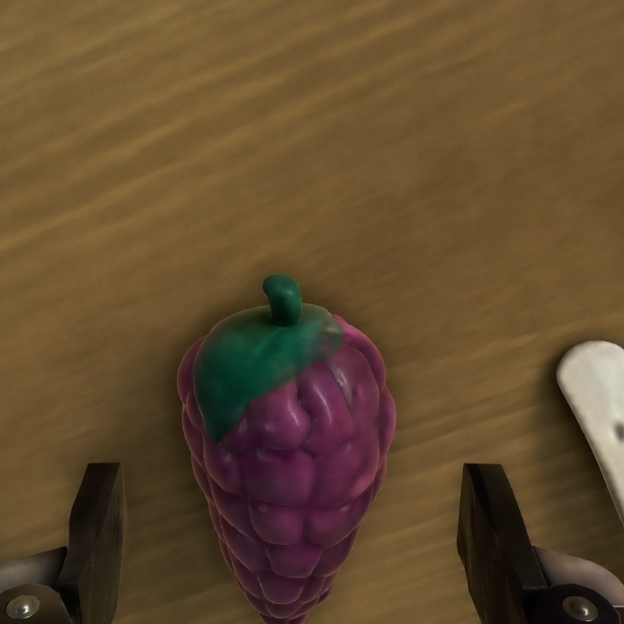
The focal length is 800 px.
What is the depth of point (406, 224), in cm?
18.5
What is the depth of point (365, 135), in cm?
17.9
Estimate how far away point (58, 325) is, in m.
0.189
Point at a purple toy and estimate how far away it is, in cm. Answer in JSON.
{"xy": [296, 404], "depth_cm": 14.5}
